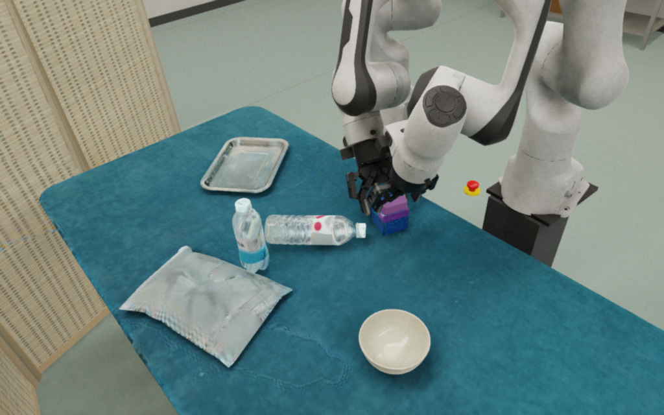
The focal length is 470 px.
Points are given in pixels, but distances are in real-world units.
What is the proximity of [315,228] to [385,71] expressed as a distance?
35.1cm

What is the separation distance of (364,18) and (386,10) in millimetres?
359

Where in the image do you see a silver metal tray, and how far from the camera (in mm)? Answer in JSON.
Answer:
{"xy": [262, 165], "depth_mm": 1299}

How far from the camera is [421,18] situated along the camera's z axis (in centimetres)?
119.9

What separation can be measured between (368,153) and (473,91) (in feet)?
0.989

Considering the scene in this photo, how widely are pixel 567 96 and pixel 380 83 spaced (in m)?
0.346

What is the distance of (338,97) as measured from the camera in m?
0.925

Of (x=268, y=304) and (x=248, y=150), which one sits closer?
(x=268, y=304)

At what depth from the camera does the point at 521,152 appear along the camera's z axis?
1.040 meters

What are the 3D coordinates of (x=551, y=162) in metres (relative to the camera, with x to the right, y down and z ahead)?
(0.466, -0.096, 1.003)

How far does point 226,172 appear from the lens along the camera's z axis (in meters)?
1.279

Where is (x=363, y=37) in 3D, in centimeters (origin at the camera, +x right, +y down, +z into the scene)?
(5.8, -31.5, 87.9)

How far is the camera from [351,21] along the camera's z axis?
2.917 feet

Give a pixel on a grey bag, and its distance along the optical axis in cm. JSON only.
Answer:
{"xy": [214, 286], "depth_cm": 92.9}

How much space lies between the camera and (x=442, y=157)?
81.5 cm

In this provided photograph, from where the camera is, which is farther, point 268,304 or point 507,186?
point 507,186

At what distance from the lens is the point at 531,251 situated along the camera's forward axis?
1113mm

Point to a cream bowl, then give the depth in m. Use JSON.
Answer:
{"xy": [383, 338], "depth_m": 0.837}

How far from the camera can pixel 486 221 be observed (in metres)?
1.190

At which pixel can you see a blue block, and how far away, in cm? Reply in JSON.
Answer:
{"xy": [403, 223], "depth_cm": 105.8}

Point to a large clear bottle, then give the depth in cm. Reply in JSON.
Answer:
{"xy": [343, 231], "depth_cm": 100.1}

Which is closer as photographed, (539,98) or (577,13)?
(577,13)

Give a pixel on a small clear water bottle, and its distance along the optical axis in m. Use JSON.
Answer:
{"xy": [250, 234], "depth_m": 0.915}
